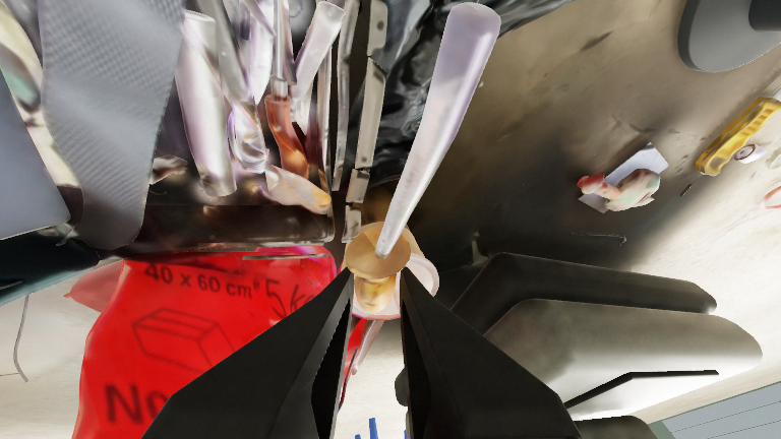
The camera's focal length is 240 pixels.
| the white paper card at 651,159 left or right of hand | right |
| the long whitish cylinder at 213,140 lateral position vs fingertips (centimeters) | 11 left |
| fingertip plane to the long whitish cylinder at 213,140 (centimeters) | 8 |
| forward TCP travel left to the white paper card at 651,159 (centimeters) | 23 |
